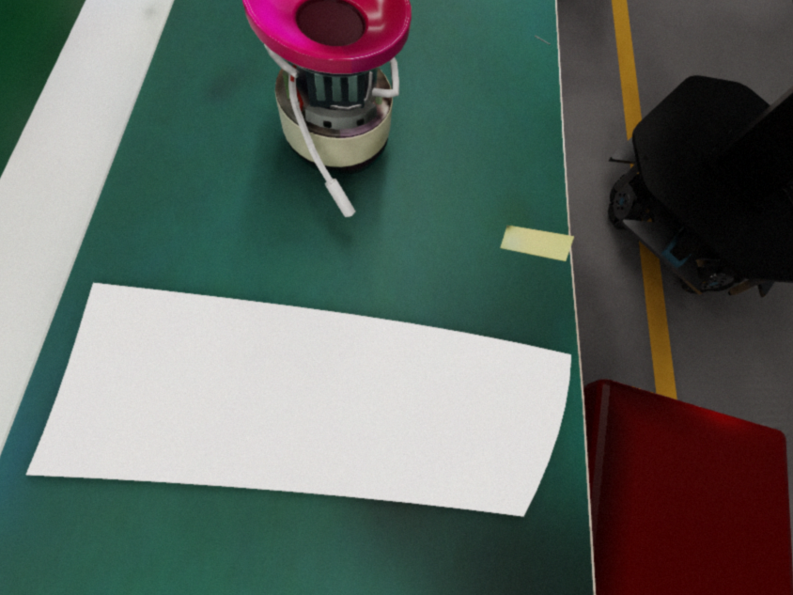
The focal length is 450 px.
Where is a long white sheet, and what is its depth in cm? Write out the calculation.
Position in the image: (396, 394)
Endpoints: (63, 378), (557, 433)
Span in the image = √((557 - 63)² + (433 - 378)²) = 497 px
Actual span ≈ 25.5 cm
Distance = focal length × actual span / span in the image = 450 × 25.5 / 497 = 23.1 cm
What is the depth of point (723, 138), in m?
1.083
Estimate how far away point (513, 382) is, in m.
0.264
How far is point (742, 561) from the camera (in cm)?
55.0
